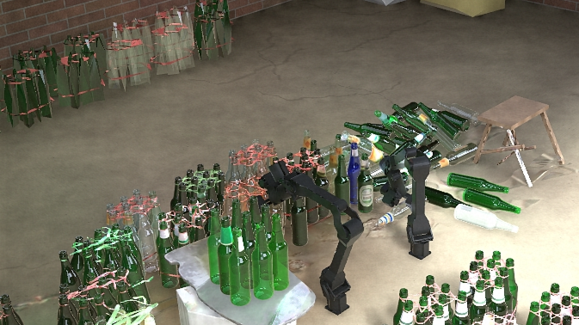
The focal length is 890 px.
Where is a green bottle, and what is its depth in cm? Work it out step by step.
Location: (459, 179)
Endpoints: (447, 178), (509, 190)
Apparent size = sqrt((509 - 447)^2 + (190 - 178)^2) = 63 px
Physical size: about 26.8 cm
Distance from the camera = focal length * physical size / apparent size = 890 * 26.8 / 63 = 378.6 cm
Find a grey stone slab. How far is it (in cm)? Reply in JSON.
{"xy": [184, 256], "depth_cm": 304.3}
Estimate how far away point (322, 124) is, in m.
4.51
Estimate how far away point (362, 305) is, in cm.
313.9
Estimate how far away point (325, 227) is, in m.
3.62
